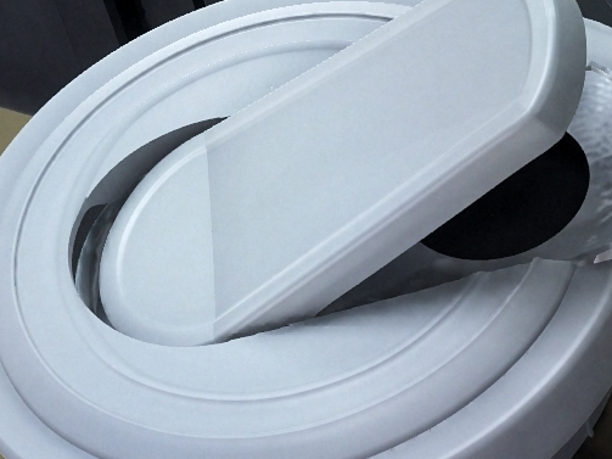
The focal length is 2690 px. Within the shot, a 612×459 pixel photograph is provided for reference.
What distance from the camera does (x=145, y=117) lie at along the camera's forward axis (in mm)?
341

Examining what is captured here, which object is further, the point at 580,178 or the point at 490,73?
the point at 580,178

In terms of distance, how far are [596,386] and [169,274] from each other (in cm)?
5.4

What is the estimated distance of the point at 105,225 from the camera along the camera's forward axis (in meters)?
0.339

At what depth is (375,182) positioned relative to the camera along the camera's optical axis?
309mm

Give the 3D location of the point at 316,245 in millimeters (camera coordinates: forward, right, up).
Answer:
(311, 1, -2)

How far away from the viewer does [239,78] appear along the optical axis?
0.342m

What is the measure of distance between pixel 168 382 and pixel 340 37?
5.6 cm

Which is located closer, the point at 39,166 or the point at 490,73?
the point at 490,73

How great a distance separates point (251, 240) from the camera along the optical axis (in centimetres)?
32.0

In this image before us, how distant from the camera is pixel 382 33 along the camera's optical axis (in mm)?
322

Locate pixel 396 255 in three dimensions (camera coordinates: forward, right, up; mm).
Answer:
(308, 10, -3)

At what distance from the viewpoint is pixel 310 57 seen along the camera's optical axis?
0.341 meters

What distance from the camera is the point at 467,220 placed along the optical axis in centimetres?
32.8

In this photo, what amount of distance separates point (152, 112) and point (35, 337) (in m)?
0.037

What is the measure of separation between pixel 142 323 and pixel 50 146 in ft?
0.105

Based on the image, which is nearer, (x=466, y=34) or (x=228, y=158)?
(x=466, y=34)

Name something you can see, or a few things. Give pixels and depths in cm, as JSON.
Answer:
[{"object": "flask lid", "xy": [251, 311], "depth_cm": 31.3}]
